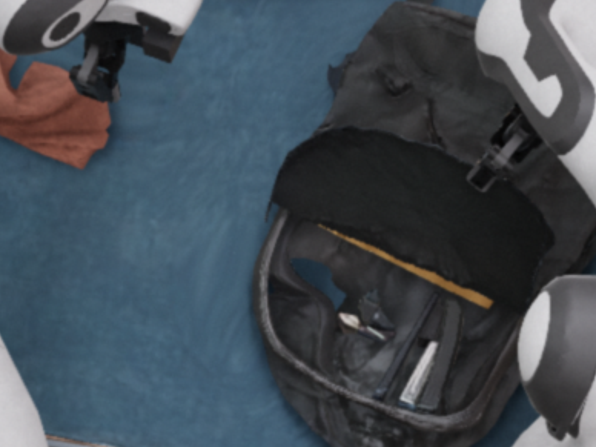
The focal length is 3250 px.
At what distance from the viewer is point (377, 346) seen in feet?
10.057

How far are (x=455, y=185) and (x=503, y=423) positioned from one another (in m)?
0.243

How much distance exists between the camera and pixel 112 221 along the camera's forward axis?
313.7 centimetres

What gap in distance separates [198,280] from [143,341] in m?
0.081

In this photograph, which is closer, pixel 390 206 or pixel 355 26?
pixel 390 206

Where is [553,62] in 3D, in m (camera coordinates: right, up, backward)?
(0.199, 0.126, -2.529)

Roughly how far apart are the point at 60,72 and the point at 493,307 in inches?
19.44

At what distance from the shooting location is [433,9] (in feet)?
10.312

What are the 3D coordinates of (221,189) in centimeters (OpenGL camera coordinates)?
(-7.3, 3.3, -314.6)

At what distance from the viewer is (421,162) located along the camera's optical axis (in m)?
2.957

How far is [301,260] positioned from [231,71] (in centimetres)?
21.4

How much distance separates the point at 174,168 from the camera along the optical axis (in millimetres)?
3158

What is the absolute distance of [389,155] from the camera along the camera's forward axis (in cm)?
296.8

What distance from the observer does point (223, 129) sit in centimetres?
317.2

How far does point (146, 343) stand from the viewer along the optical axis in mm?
3085
